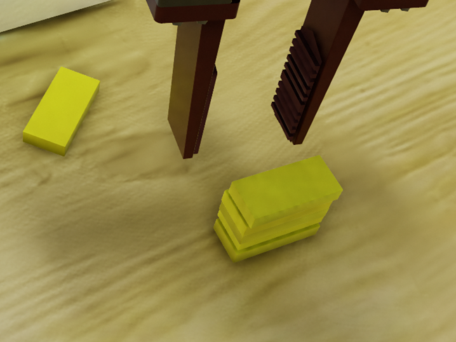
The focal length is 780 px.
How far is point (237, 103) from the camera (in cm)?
40.0
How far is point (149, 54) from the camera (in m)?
0.404
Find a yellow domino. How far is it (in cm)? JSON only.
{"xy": [286, 186], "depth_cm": 32.9}
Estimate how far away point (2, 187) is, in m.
0.340
